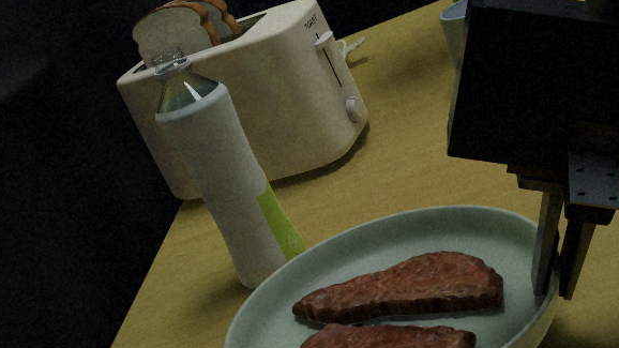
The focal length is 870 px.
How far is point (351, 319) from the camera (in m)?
0.555
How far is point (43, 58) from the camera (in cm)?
108.0
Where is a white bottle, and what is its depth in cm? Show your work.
Pixel: (207, 112)
Endpoints: (192, 178), (250, 147)
Span in pixels = sqrt((250 - 192)**2 + (178 - 147)**2) = 66 px
True span ~ 5.4 cm
Distance = focal length * true span / span in pixels = 870 * 5.4 / 66 = 71.2 cm
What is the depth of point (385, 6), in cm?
189.3
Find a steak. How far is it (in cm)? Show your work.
Pixel: (446, 278)
Endpoints: (302, 298), (501, 276)
Span in pixels = sqrt((501 - 302)**2 + (298 - 276)**2) = 200 px
True span ~ 13.7 cm
Distance = focal length * true span / span in pixels = 870 * 13.7 / 200 = 59.6 cm
